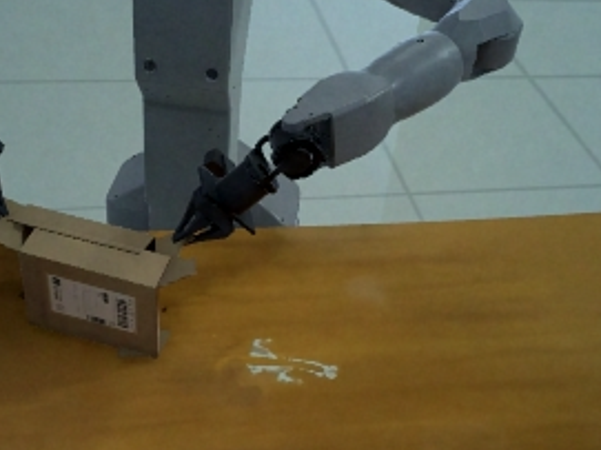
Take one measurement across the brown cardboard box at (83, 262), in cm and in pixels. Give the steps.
Real size ≈ 17.2 cm
Edges: (69, 334), (92, 219)
Size in pixels = √((92 - 69)² + (334 - 219)²) = 117 px
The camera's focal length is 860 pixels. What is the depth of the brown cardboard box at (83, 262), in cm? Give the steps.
Distance from the camera = focal length · real size / size in pixels = 860 · 17.2 / 117 = 126.4 cm
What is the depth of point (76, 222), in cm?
123.8
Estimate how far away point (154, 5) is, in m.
1.577
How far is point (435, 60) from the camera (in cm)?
126.0
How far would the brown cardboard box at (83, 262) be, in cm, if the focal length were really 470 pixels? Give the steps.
Distance from the camera = focal length · real size / size in pixels = 470 · 17.2 / 117 = 69.1 cm
